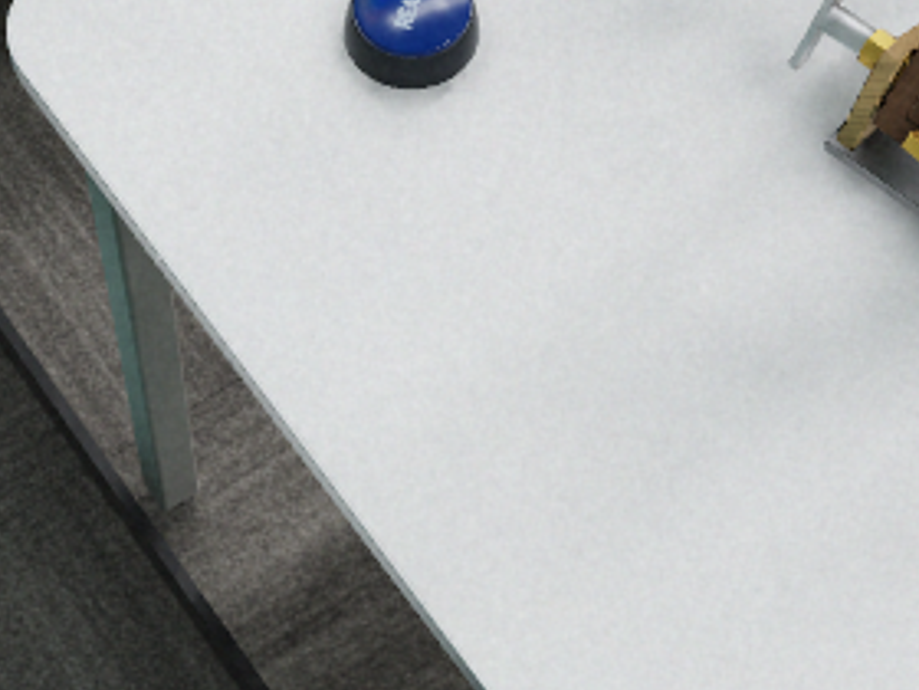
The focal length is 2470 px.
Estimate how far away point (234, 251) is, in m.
1.54
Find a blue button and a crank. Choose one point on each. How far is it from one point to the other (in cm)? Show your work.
Blue button: pixel (408, 31), depth: about 156.3 cm
Crank: pixel (835, 18), depth: about 150.0 cm
Gap in the image plane: about 25.3 cm
Depth gap = 156.3 - 150.0 = 6.3 cm
Distance = sqrt(gap in the image plane^2 + depth gap^2) = sqrt(25.3^2 + 6.3^2) = 26.1 cm
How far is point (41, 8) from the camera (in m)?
1.63
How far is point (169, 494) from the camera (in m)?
2.24
